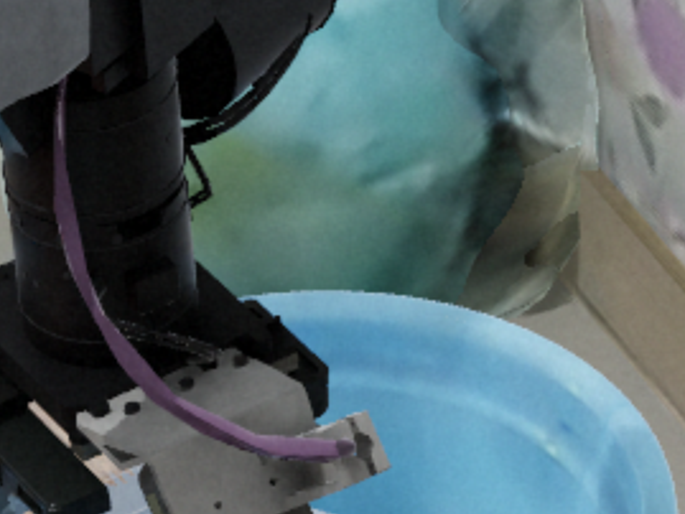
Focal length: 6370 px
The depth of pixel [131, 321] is 7 feet.
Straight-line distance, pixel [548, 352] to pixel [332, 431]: 1 foot.
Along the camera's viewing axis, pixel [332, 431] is 6 feet out.
